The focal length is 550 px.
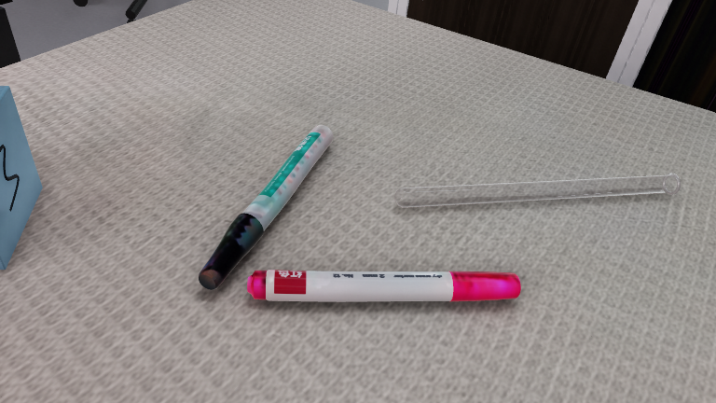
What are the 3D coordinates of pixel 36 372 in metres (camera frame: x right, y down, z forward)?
(-0.143, 0.076, 0.244)

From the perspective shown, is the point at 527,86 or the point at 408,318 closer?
the point at 408,318

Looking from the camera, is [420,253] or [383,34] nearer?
[420,253]

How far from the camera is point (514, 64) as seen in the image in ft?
1.805

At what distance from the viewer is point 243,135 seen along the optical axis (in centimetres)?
40.4

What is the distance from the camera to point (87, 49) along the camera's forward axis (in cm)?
48.3

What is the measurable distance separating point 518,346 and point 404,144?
0.612 feet

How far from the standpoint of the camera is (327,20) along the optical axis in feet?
1.941

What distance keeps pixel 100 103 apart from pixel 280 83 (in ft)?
0.469

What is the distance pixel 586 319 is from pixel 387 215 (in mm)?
130

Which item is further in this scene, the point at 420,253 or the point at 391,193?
the point at 391,193

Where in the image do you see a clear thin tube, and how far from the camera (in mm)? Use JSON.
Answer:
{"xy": [659, 187], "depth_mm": 389}

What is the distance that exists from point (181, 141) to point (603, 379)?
305 mm

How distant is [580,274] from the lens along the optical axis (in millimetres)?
327

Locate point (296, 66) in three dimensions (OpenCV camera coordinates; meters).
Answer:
(-0.056, -0.123, 0.499)

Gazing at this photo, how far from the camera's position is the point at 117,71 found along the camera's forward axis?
0.459 m

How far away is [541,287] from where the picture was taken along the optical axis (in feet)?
1.033

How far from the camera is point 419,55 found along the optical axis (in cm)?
54.5
